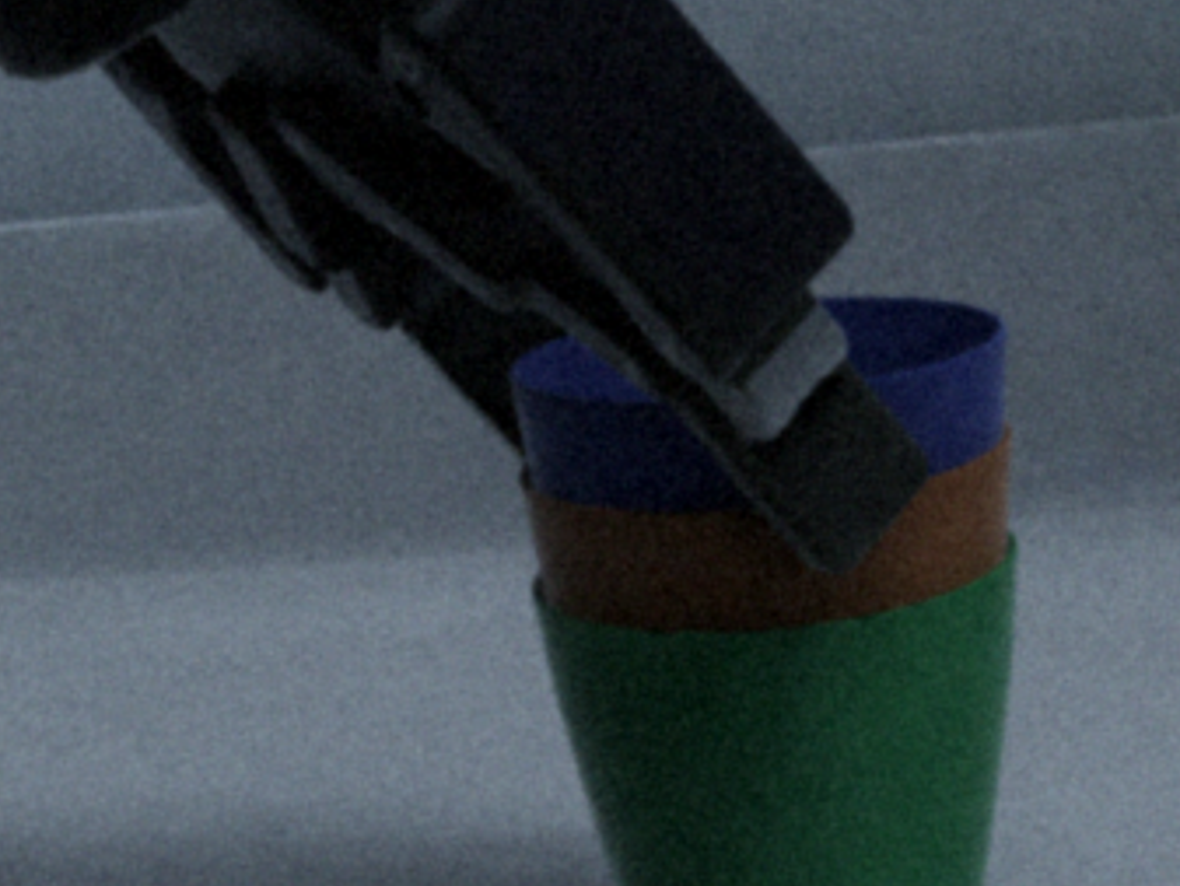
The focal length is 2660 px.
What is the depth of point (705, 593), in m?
0.39
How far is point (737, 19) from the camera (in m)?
0.72
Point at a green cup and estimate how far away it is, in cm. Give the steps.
Position in the image: (863, 838)
Edges: (595, 825), (997, 786)
Apparent size = √((997 − 595)² + (825 − 786)²) = 404 px
Physical size ≈ 6.3 cm
Distance = focal length × physical size / apparent size = 2660 × 6.3 / 404 = 41.5 cm
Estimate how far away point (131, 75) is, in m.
0.41
